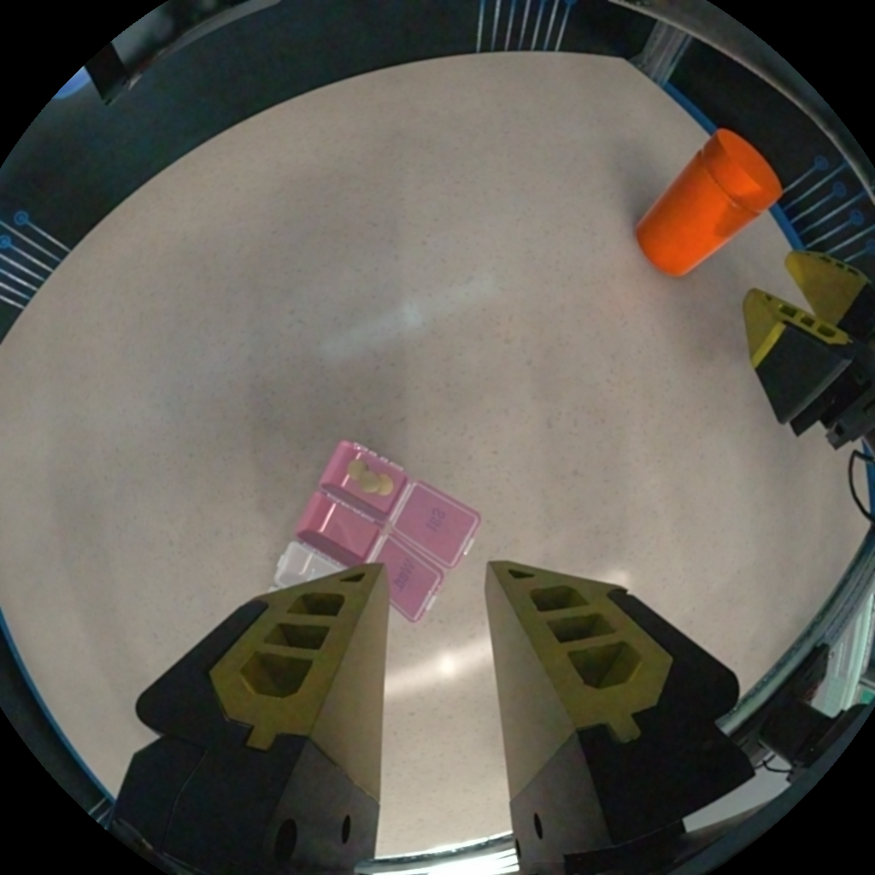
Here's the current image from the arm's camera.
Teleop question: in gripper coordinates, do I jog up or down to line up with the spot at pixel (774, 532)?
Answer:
down
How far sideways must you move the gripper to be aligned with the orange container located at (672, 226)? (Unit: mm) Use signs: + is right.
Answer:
153
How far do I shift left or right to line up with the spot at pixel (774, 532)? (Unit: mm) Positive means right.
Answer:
277
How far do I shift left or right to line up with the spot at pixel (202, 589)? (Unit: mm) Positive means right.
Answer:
-150
